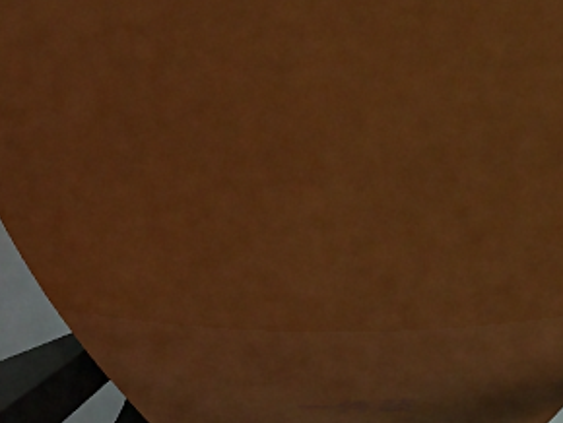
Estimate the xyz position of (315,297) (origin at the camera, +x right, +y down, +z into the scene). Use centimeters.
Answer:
(0.3, 0.9, 4.6)

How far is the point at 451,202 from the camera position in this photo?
0.116ft

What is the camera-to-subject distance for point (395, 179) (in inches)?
1.35

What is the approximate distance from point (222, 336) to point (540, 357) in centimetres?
4.6

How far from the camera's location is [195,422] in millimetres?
78

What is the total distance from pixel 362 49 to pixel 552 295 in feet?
0.124

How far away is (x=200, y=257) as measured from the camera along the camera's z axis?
44mm

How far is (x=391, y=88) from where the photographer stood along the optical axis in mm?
29

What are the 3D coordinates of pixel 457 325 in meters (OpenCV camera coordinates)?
(0.021, 0.014, 0.048)

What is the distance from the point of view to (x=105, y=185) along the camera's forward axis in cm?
3.9

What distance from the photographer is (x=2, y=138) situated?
0.037 m

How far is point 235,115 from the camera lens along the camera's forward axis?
32mm

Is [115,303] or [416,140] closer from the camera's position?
[416,140]

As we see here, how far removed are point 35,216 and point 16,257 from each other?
207mm

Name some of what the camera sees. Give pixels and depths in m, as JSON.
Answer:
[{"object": "brown cardboard box", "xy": [397, 262], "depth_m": 0.041}]

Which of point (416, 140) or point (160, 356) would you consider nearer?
point (416, 140)

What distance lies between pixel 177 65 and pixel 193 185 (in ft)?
0.036

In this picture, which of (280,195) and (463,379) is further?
(463,379)
